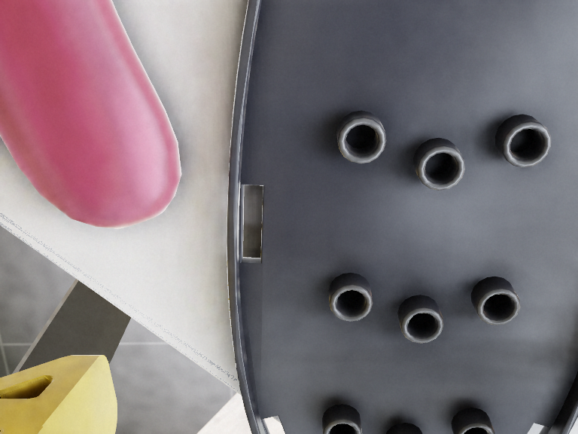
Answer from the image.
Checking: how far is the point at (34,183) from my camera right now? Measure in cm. 8.5 cm.
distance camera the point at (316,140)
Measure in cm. 8.6 cm.
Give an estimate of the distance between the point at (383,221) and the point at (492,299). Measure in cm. 2.1 cm.
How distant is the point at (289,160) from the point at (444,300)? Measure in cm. 3.2 cm.
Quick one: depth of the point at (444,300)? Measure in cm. 9.6 cm.
